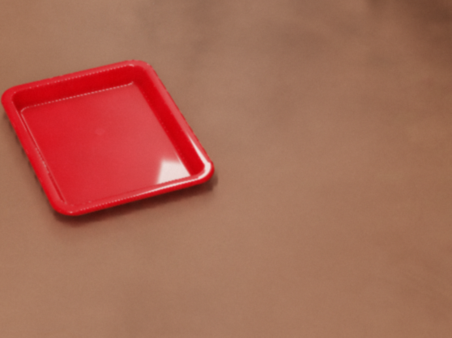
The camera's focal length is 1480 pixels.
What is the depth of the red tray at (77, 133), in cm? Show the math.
Physical size ≈ 26.2 cm
Edges: (26, 155), (182, 115)
Size in the image = √((182 − 26)² + (155 − 115)²) = 161 px
Depth = focal length × physical size / size in the image = 1480 × 26.2 / 161 = 240.8 cm
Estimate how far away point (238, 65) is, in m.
2.55
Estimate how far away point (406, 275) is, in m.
2.16
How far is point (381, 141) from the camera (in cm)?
239.3
